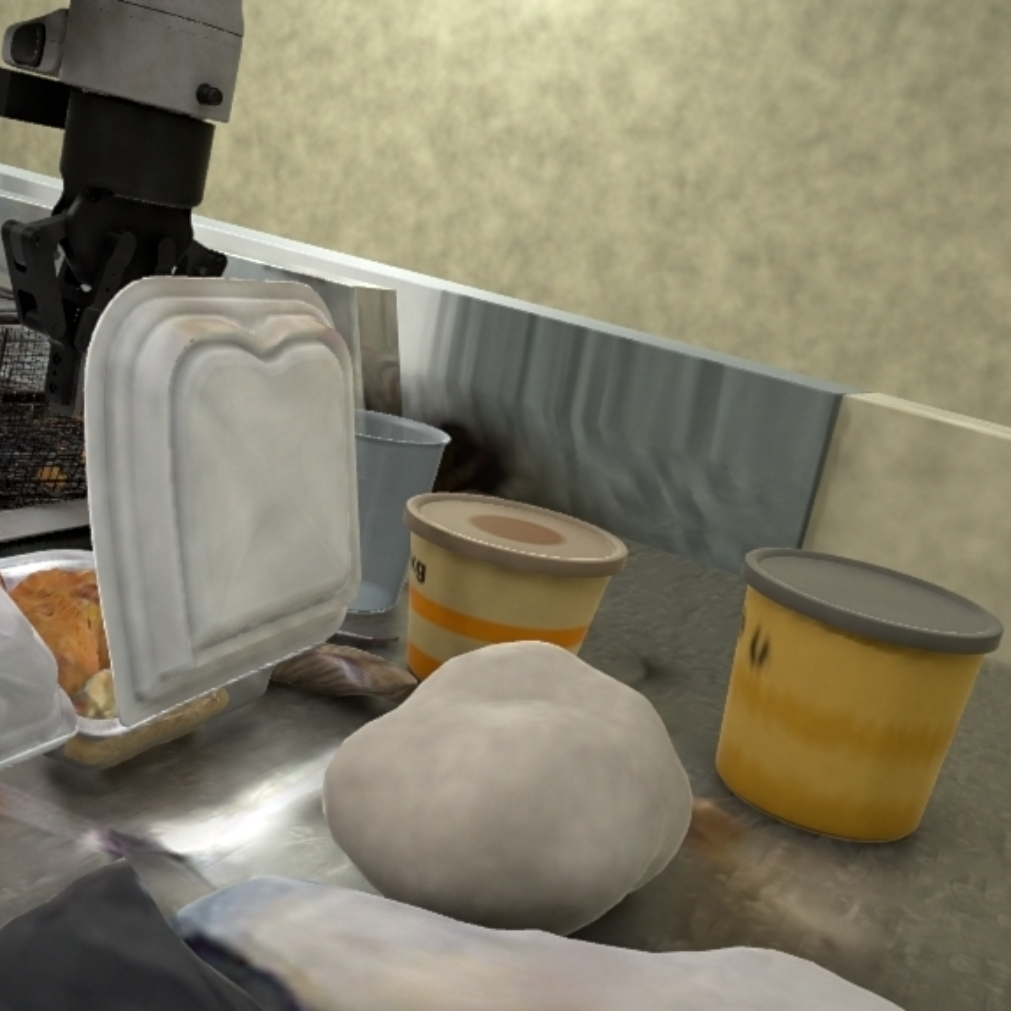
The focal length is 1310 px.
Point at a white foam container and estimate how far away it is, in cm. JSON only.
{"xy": [271, 381], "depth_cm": 61.7}
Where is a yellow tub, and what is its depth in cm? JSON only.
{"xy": [867, 725], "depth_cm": 70.7}
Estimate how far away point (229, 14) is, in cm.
68.7
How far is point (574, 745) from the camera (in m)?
0.531
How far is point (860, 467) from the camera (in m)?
1.267
